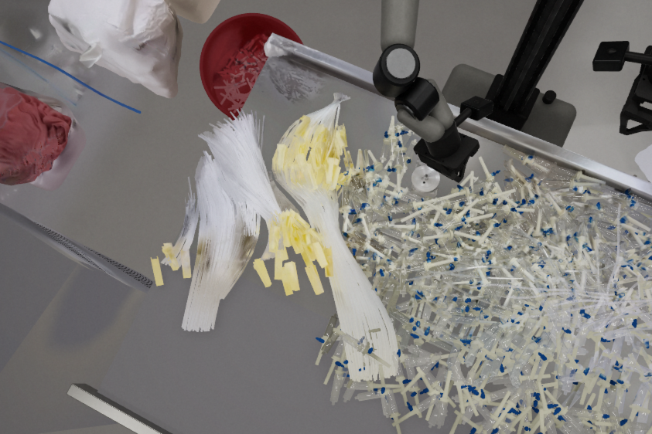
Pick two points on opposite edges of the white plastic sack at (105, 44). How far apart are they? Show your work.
Actual size: about 48.7 cm
Edges: (63, 44), (181, 44)
Apparent size = 181 - 63 = 118 px
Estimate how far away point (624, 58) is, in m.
0.75
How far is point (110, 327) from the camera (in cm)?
112.3
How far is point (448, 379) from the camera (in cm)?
84.8
